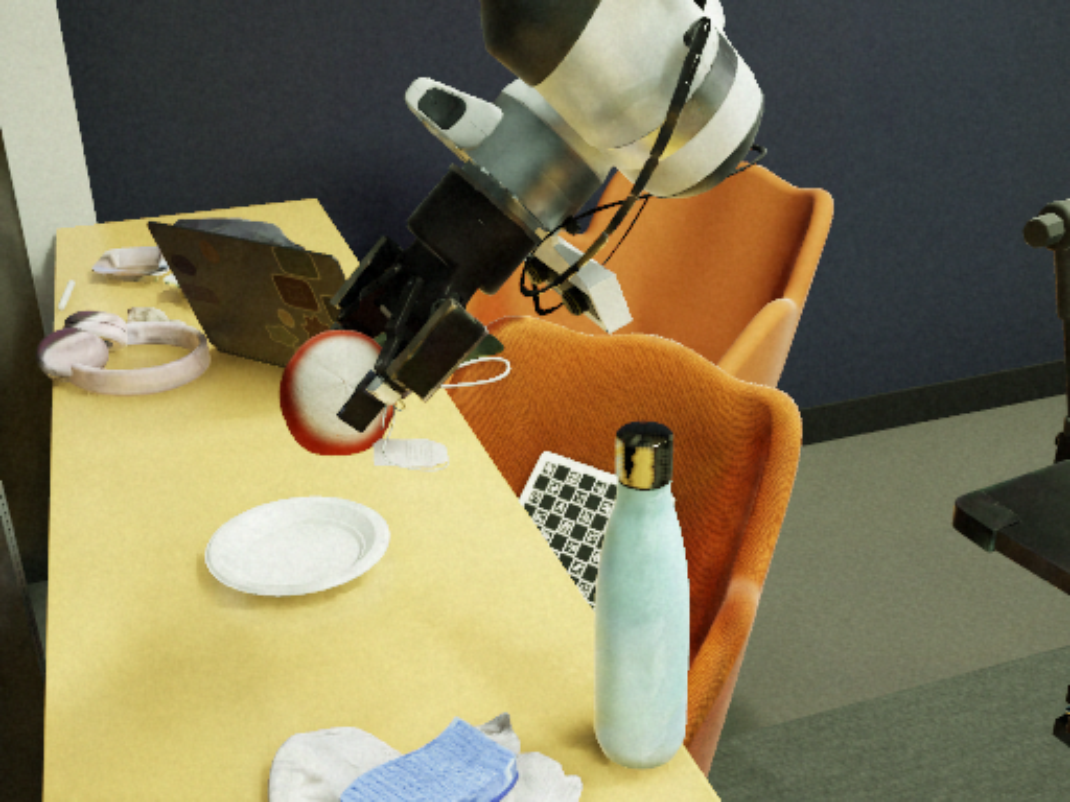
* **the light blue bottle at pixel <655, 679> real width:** 7cm
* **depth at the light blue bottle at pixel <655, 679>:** 85cm
